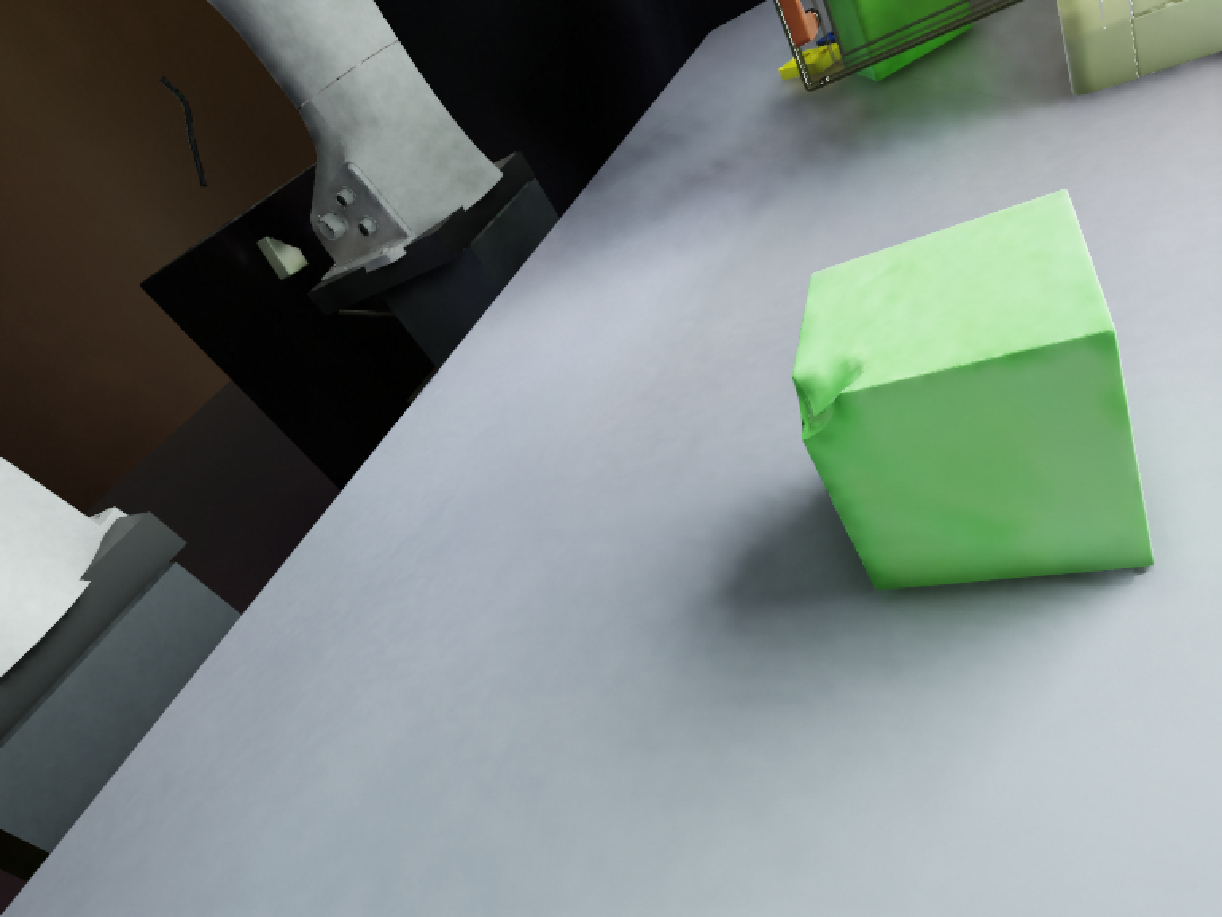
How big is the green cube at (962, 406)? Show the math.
Physical size ≈ 7.0 cm
Edges: (933, 232), (991, 579)
Size in the image = √((991 - 933)² + (579 - 232)²) = 352 px
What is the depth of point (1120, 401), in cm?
11.0
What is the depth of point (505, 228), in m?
0.684
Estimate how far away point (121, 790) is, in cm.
25.5
